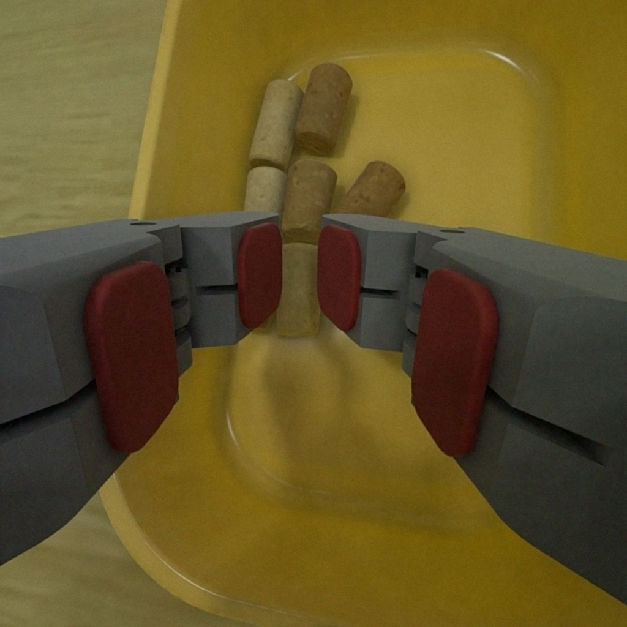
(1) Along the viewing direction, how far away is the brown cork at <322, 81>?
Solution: About 6.6 inches.
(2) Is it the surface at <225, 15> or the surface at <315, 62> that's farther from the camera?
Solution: My answer is the surface at <315, 62>.
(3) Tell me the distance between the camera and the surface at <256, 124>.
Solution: Looks like 7.6 inches.
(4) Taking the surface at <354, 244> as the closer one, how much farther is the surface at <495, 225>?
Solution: Approximately 2.4 inches.
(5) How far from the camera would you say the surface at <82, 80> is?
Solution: The camera is 9.1 inches from the surface at <82, 80>.
